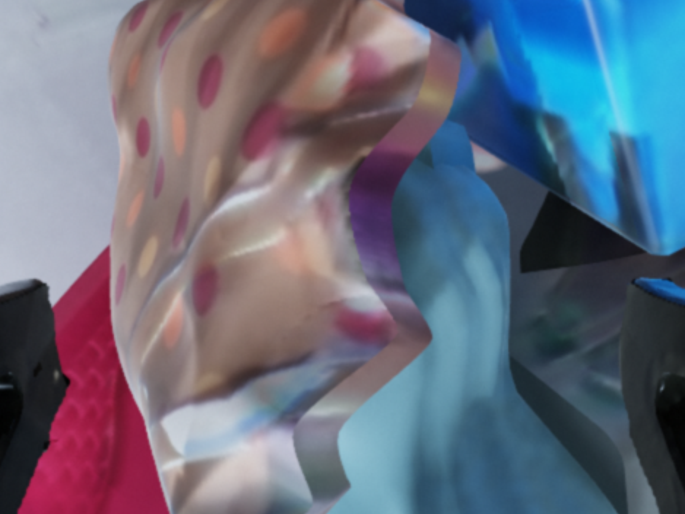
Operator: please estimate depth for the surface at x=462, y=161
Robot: 184 mm.
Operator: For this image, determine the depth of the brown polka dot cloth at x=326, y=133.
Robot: 130 mm.
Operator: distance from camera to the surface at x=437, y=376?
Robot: 164 mm.
